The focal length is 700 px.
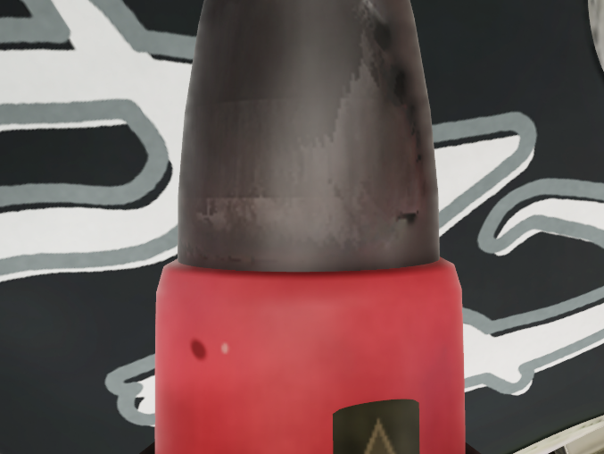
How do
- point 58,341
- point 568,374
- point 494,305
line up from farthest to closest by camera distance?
1. point 568,374
2. point 494,305
3. point 58,341

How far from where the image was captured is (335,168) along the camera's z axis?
0.135m

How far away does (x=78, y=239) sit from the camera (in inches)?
12.35

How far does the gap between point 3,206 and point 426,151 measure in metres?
0.214

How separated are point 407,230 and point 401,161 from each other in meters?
0.014

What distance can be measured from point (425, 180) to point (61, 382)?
26.7 cm

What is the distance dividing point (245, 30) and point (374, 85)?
0.090ft

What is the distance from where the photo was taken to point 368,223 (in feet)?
0.450

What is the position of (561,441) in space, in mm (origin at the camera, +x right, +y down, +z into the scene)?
(179, 147, 475)

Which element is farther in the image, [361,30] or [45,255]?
[45,255]

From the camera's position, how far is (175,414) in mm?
144

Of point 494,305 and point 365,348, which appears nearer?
point 365,348

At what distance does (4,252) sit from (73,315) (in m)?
0.045

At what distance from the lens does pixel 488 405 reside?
1.429 ft

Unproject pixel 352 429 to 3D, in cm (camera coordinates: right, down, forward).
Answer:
(1.0, 3.8, 13.1)

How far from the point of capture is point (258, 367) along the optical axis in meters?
0.132

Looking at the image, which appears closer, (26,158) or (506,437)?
(26,158)

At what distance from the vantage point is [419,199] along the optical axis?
0.145m

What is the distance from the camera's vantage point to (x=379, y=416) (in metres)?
0.132

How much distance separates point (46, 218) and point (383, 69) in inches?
8.24

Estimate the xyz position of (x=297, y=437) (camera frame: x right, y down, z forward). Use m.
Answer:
(-0.001, 0.040, 0.130)

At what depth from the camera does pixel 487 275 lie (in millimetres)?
380

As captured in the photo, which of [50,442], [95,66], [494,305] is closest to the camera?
[95,66]
